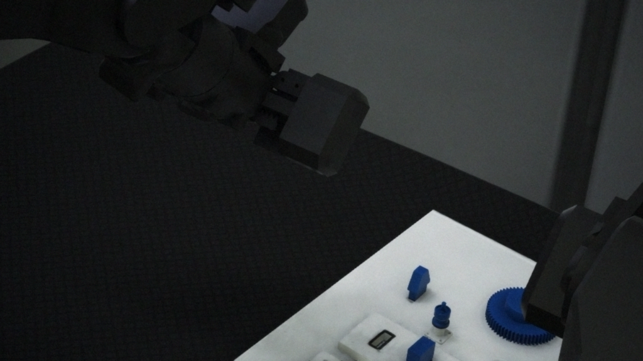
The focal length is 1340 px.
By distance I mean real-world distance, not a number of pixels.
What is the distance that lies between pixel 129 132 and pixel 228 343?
0.315 m

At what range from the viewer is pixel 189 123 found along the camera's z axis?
132.6 centimetres

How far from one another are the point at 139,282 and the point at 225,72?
0.308 metres

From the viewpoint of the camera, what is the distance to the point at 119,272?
1130 millimetres

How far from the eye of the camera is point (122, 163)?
1.260 meters

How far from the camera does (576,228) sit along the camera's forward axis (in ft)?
2.073

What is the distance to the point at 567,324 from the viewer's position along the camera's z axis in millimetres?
440

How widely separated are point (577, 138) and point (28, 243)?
3.786 ft

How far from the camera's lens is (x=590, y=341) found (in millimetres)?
424

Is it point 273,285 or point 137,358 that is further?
point 273,285

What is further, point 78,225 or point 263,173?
point 263,173

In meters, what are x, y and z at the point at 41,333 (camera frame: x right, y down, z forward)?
(-0.222, 0.122, 1.061)

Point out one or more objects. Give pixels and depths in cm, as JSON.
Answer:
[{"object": "blue stepped cylinder", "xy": [443, 323], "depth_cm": 107.4}]

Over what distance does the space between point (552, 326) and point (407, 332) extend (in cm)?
44.4

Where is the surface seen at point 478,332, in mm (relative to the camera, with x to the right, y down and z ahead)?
(128, 124, 1094)

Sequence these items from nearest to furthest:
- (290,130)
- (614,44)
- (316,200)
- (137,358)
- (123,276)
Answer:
1. (290,130)
2. (137,358)
3. (123,276)
4. (316,200)
5. (614,44)

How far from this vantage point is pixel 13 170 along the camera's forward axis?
1.237 m

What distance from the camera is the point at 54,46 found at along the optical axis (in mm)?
1420
